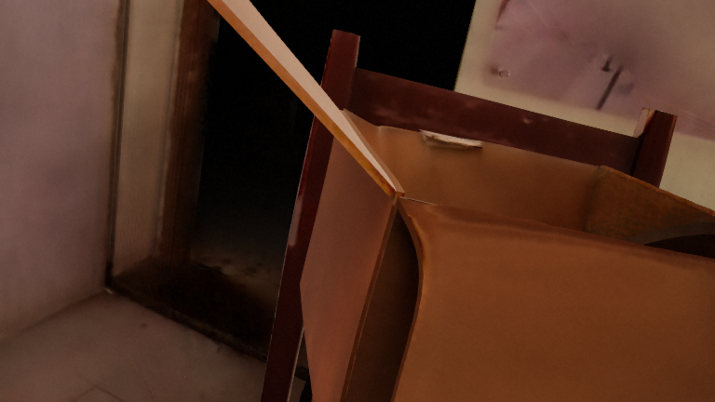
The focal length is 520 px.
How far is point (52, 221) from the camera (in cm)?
131.9
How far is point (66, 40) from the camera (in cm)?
119.9
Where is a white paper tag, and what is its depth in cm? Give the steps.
Location: (444, 137)
Edge pixels: (424, 133), (484, 146)
Size in the image = sqrt((484 - 424)^2 + (146 - 133)^2) = 61 px
Physical size ≈ 5.1 cm
Depth = focal length * physical size / size in the image = 520 * 5.1 / 61 = 43.5 cm
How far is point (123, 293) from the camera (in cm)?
156.3
